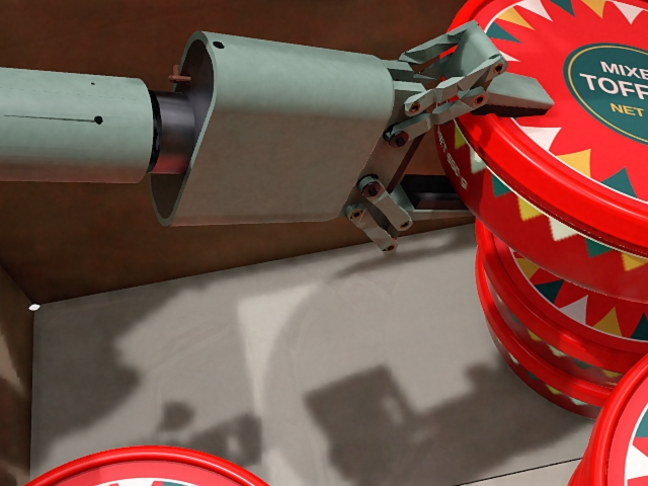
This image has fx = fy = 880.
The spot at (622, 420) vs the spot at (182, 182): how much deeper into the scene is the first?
10.5 cm
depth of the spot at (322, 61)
40.0 cm
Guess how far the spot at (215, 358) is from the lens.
76.7 cm
